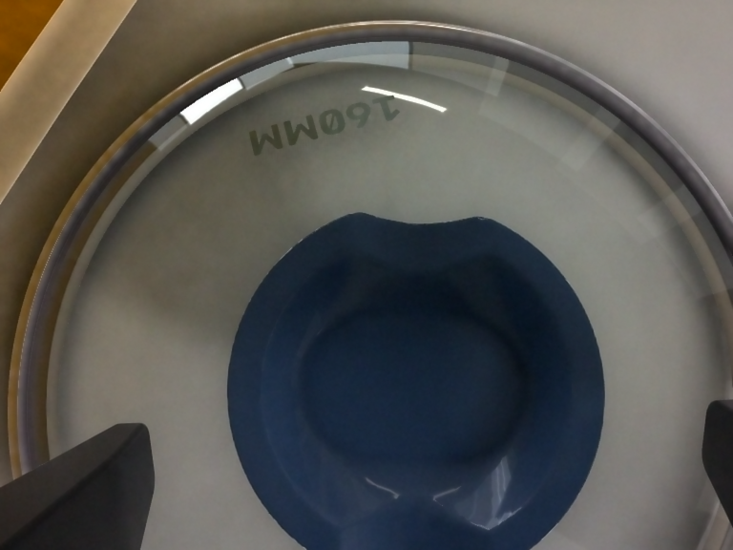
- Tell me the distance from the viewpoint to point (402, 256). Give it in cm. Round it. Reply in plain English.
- The camera sees point (402, 256) at a depth of 13 centimeters.
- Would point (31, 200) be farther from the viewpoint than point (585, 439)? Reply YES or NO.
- YES.
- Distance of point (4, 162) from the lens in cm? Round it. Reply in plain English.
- Seen from the camera, point (4, 162) lies at a depth of 11 centimeters.
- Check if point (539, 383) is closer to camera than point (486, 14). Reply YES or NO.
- YES.
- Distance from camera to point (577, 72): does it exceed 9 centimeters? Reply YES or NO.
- YES.
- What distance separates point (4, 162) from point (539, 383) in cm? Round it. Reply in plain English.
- The real-world distance between point (4, 162) and point (539, 383) is approximately 9 centimeters.
